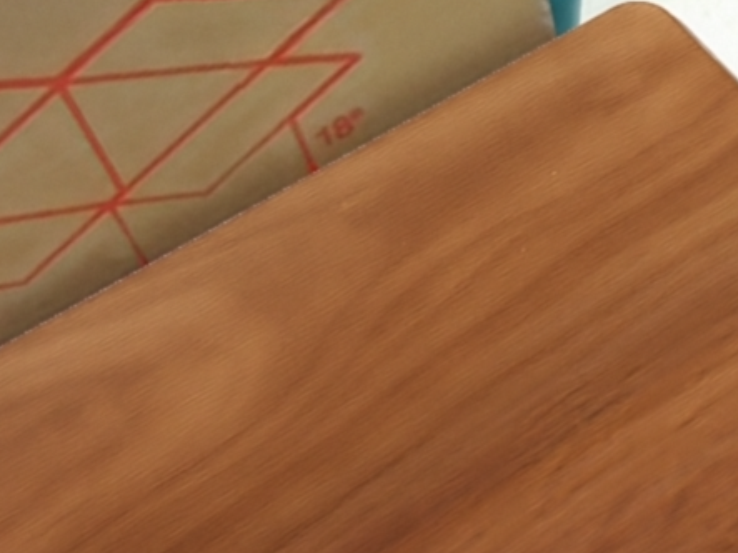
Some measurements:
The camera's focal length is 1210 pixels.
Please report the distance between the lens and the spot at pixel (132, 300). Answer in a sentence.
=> The spot at pixel (132, 300) sits about 315 millimeters away.
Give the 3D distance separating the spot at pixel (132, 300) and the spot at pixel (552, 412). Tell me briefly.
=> Roughly 110 millimeters.
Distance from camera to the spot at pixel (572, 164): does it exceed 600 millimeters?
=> No
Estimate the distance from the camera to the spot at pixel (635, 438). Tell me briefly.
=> 277 millimeters from the camera.
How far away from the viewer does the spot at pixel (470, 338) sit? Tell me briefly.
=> Maybe 295 millimeters.
